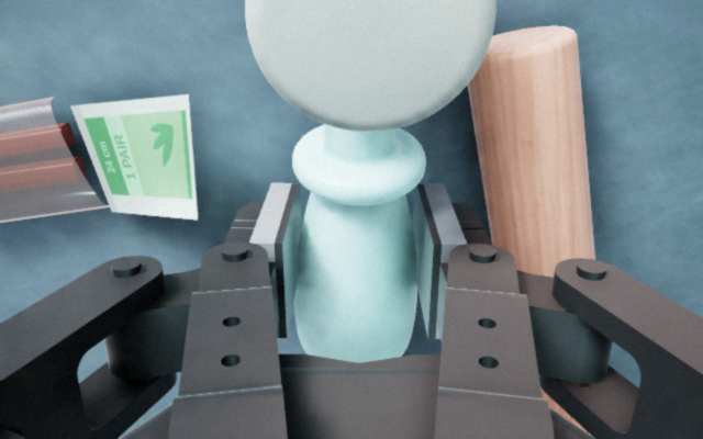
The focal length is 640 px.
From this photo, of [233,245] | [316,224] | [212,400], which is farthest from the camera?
[316,224]

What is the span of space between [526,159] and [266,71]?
0.254ft

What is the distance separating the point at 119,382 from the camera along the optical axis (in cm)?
11.5

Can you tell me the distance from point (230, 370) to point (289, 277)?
59mm

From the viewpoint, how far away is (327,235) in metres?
0.140

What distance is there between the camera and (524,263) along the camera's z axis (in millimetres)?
159

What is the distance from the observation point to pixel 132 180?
16.4 centimetres

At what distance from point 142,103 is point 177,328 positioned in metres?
0.064

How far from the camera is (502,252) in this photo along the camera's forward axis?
0.392 ft

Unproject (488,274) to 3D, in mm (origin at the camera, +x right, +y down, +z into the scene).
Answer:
(24, 10, 112)

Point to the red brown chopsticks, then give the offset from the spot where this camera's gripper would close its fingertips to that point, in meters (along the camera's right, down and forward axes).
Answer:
(33, 180), offset (-0.083, -0.013, 0.007)

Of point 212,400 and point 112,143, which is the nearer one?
point 212,400

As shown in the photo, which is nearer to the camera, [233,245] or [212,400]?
[212,400]

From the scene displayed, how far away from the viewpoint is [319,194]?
5.13 inches

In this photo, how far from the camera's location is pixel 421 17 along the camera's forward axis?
0.273 feet

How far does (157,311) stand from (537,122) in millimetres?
89

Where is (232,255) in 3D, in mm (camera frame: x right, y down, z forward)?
(-21, 6, 115)

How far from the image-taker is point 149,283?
110mm
